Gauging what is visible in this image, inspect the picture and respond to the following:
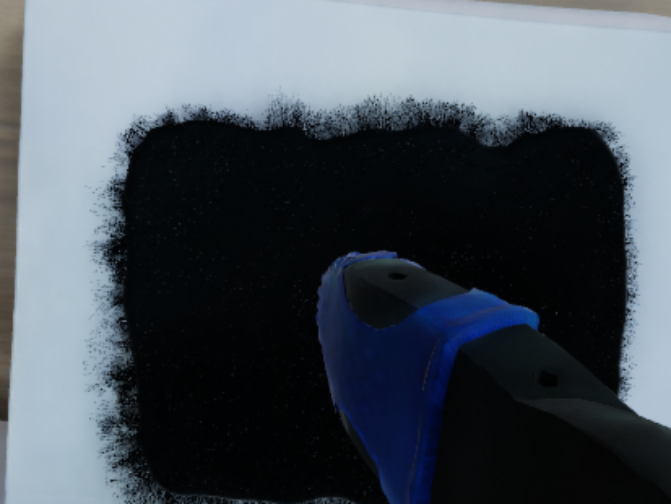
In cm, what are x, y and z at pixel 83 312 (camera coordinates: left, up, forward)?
(4.8, -1.2, 16.7)

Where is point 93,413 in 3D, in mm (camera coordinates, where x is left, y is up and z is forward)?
(47, -31, 173)

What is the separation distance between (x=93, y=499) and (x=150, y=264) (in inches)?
2.02

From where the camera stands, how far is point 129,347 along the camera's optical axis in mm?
169

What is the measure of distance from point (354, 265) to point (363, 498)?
8.9 centimetres

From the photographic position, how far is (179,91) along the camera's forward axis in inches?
6.23

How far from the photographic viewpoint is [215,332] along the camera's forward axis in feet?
0.550

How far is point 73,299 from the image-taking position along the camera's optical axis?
16.6 cm

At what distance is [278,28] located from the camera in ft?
0.519

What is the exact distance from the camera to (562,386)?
86 millimetres

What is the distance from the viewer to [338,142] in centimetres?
16.2

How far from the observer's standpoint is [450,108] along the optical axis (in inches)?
6.52
